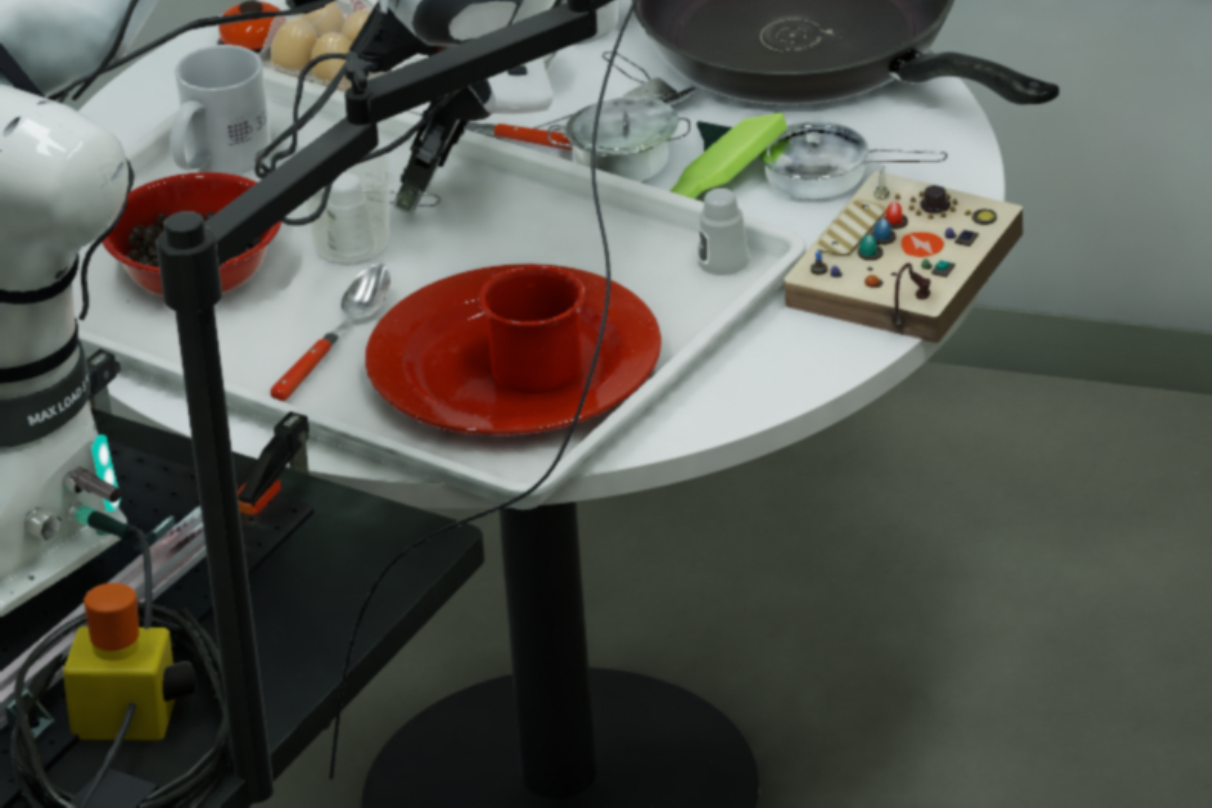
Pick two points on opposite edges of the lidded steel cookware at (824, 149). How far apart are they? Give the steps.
Actual size ≈ 9.4 cm
Edge pixels: (764, 149), (865, 149)
Apparent size = 865 − 764 = 101 px
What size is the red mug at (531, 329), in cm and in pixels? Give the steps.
Actual size ≈ 11.4 cm
Edge pixels: (531, 266), (531, 394)
Apparent size = 394 − 266 = 128 px
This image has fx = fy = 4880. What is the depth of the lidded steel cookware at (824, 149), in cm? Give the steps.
Distance = focal length × actual size / apparent size = 4880 × 9.4 / 101 = 454.2 cm
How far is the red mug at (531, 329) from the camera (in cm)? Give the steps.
Distance = focal length × actual size / apparent size = 4880 × 11.4 / 128 = 434.6 cm
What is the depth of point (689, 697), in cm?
501.7
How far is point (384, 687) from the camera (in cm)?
506.6
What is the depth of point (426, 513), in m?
3.962
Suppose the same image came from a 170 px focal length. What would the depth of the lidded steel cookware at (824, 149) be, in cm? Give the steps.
Distance = focal length × actual size / apparent size = 170 × 9.4 / 101 = 15.8 cm
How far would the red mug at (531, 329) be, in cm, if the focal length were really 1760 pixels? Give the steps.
Distance = focal length × actual size / apparent size = 1760 × 11.4 / 128 = 156.8 cm
